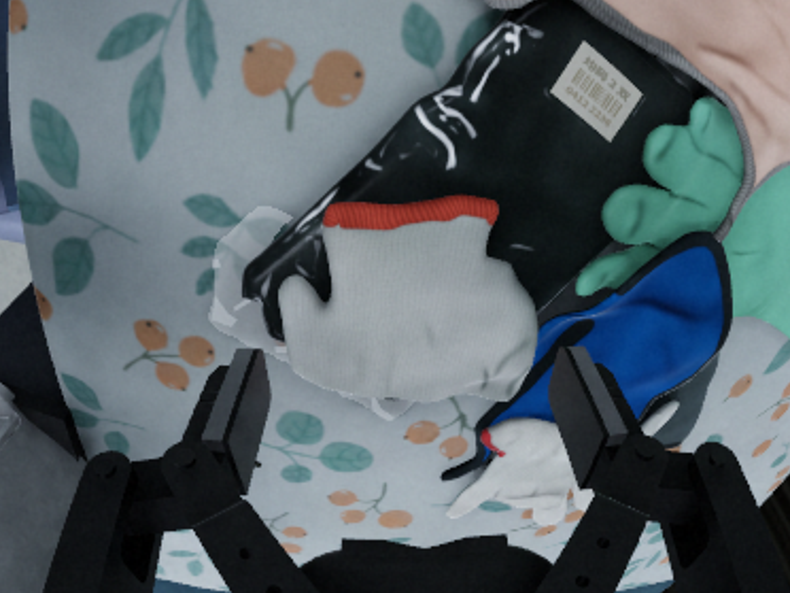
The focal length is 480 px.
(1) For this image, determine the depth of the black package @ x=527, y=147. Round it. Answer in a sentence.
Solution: The black package @ x=527, y=147 appears at a camera distance of 0.18 meters.
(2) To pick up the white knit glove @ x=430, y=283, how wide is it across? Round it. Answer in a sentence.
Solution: The span of the white knit glove @ x=430, y=283 from edge to edge is 0.11 meters.
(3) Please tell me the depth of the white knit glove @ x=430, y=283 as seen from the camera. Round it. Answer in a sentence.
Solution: The estimated depth of the white knit glove @ x=430, y=283 from the camera is 0.20 meters.
